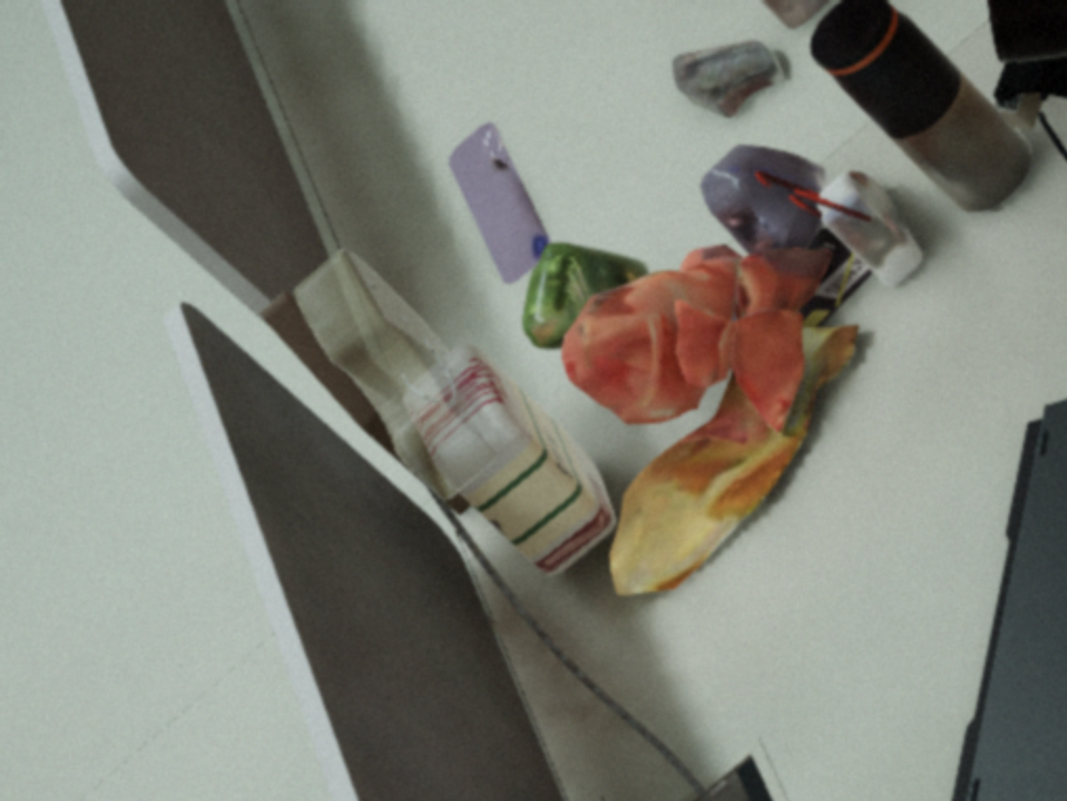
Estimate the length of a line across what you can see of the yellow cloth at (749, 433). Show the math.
True span: about 25.0 cm
Edges: (614, 582), (850, 325)
Span in the image = sqrt((850 - 614)^2 + (582 - 325)^2) = 349 px
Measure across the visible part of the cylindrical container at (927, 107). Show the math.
True span: about 18.8 cm
Edges: (832, 8), (1012, 194)
Span in the image = sqrt((1012 - 832)^2 + (194 - 8)^2) = 259 px
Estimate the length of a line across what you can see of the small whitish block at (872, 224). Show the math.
True span: about 8.8 cm
Edges: (830, 182), (916, 268)
Span in the image = sqrt((916 - 830)^2 + (268 - 182)^2) = 122 px
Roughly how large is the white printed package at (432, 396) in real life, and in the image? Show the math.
True span: about 28.4 cm
Edges: (308, 277), (590, 548)
Span in the image = sqrt((590 - 308)^2 + (548 - 277)^2) = 391 px
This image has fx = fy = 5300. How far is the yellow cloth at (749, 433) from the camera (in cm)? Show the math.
Depth = focal length * true span / span in the image = 5300 * 25.0 / 349 = 379.7 cm
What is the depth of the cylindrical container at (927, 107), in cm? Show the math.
Depth = focal length * true span / span in the image = 5300 * 18.8 / 259 = 384.7 cm
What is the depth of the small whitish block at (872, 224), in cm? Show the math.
Depth = focal length * true span / span in the image = 5300 * 8.8 / 122 = 382.3 cm
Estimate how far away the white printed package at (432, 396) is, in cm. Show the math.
Depth = focal length * true span / span in the image = 5300 * 28.4 / 391 = 385.0 cm
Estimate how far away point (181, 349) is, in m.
3.724
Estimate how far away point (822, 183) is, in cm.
388.5
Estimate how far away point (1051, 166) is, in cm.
378.8
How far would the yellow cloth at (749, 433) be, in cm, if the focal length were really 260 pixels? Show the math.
Depth = focal length * true span / span in the image = 260 * 25.0 / 349 = 18.6 cm
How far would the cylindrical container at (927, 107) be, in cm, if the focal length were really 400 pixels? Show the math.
Depth = focal length * true span / span in the image = 400 * 18.8 / 259 = 29.0 cm
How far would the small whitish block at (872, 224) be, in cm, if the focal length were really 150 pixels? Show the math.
Depth = focal length * true span / span in the image = 150 * 8.8 / 122 = 10.8 cm
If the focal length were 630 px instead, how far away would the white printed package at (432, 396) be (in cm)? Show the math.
Depth = focal length * true span / span in the image = 630 * 28.4 / 391 = 45.8 cm
